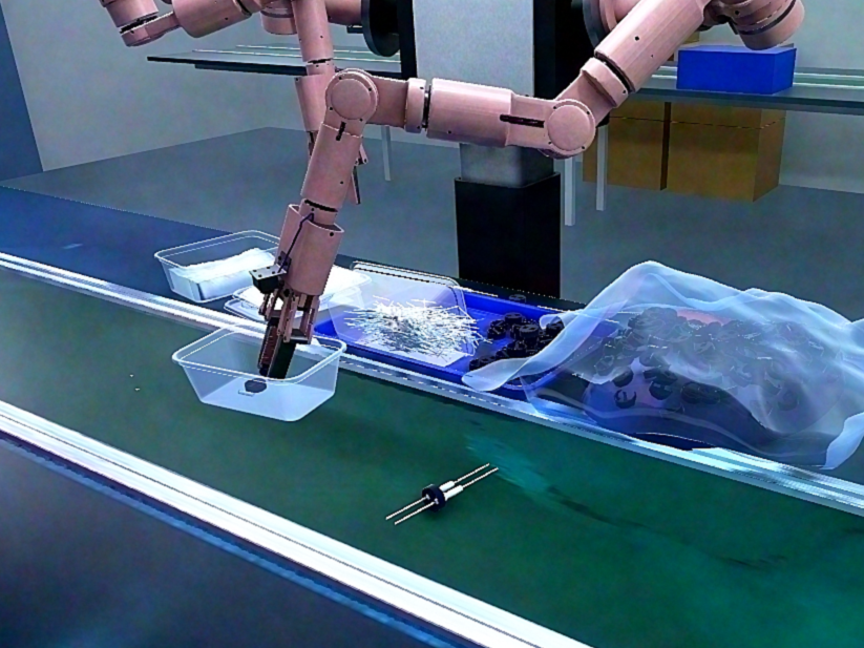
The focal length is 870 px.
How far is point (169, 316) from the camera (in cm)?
133.5
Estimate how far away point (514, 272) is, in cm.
146.8
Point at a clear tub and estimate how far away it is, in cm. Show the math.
Pixel: (417, 331)
Edge pixels: (334, 294), (470, 328)
Size in the image = sqrt((470 - 334)**2 + (328 - 294)**2) = 140 px
Physical size ~ 18.1 cm
Depth = focal length * physical size / size in the image = 870 * 18.1 / 140 = 112.5 cm
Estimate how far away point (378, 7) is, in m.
1.419
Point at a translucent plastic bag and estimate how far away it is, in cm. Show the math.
Pixel: (644, 346)
Edge pixels: (668, 446), (709, 279)
Size in the image = sqrt((709 - 668)**2 + (446 - 279)**2) = 172 px
Physical size ~ 19.2 cm
Depth = focal length * physical size / size in the image = 870 * 19.2 / 172 = 97.1 cm
